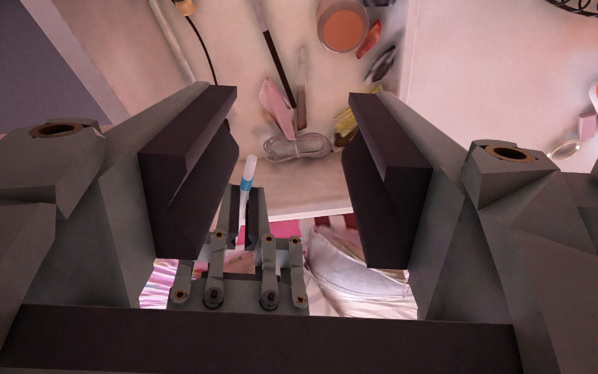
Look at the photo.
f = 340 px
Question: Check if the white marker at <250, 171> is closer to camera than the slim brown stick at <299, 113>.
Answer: Yes.

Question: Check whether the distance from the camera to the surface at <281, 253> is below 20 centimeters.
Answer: No.

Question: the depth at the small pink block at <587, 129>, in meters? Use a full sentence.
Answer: Along the camera's viewing axis, the small pink block at <587, 129> is 0.212 meters out.

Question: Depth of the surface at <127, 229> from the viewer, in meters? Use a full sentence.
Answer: From the viewpoint of this photo, the surface at <127, 229> is 0.052 meters away.

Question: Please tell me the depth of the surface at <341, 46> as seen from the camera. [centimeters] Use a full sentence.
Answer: The camera is separated from the surface at <341, 46> by 29.1 centimeters.

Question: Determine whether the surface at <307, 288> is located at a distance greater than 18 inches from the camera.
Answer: Yes.

